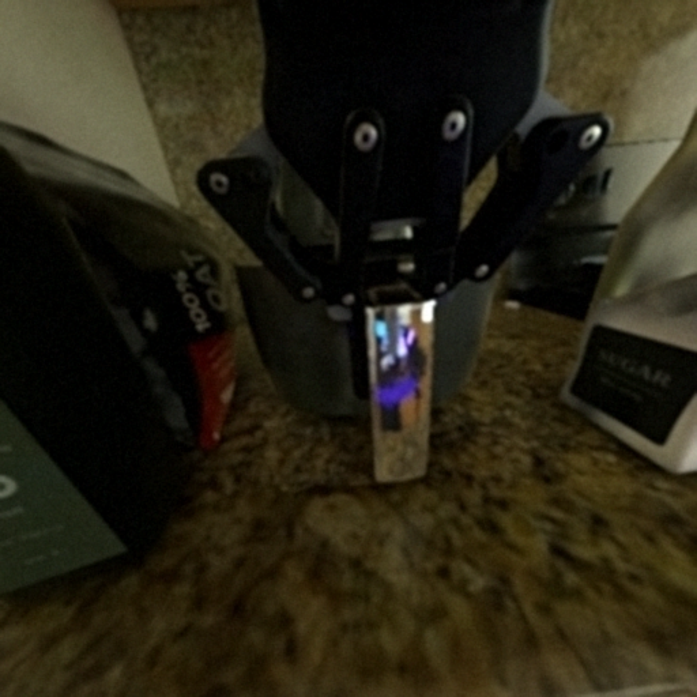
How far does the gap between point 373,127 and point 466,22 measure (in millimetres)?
30

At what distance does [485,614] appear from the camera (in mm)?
104

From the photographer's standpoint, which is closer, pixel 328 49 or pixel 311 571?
pixel 328 49

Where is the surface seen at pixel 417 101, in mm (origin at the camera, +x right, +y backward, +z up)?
(20, -64, 71)

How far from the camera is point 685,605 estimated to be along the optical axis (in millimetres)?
102

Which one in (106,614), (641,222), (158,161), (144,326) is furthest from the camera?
(158,161)

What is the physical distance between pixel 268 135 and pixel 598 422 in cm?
30.5

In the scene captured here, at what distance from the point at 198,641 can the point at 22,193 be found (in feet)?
0.716

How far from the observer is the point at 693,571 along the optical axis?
112mm

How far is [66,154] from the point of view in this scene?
0.775 ft

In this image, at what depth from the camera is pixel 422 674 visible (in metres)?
0.091

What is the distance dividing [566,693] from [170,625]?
0.172 m

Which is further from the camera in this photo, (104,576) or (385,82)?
(104,576)

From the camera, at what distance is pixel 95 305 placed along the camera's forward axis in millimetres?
126

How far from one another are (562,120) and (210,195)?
113 mm

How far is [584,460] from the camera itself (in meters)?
0.170

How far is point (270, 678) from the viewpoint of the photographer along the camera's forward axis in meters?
0.093

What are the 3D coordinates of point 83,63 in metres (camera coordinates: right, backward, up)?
(-0.392, -0.332, 0.422)

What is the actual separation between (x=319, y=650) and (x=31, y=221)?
23.0cm

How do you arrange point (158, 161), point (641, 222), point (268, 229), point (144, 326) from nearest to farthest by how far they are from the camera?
point (268, 229) < point (144, 326) < point (641, 222) < point (158, 161)

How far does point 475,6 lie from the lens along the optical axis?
0.054m

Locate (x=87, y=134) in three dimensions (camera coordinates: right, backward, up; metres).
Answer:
(-0.381, -0.328, 0.313)
